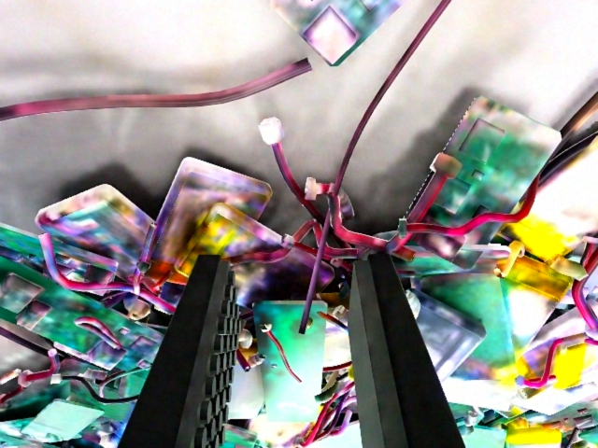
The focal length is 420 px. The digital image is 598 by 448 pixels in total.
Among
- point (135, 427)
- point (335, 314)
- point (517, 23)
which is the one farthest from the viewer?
point (335, 314)

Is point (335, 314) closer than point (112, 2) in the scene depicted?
No

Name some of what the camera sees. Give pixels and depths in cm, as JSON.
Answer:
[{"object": "green circuit board", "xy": [309, 362], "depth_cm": 11.3}]

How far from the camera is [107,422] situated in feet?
0.53

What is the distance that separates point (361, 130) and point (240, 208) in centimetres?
3.2

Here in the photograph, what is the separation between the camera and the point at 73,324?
111 mm

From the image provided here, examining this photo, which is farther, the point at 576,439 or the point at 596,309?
the point at 576,439

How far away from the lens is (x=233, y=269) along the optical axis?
0.10 metres

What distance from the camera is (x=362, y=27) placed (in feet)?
0.24

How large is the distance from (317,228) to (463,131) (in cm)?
3.9

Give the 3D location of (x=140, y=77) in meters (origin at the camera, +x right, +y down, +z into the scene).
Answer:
(-0.032, -0.029, 0.083)

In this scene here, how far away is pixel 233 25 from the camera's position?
7.6 centimetres

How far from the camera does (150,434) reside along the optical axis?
0.179 ft

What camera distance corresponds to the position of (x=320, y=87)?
8.4cm

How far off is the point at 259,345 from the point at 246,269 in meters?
0.02

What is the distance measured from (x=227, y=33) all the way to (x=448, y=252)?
0.200ft

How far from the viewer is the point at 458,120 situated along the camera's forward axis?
0.294 feet

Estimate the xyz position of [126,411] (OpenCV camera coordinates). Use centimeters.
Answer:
(-6.0, 6.6, 14.6)
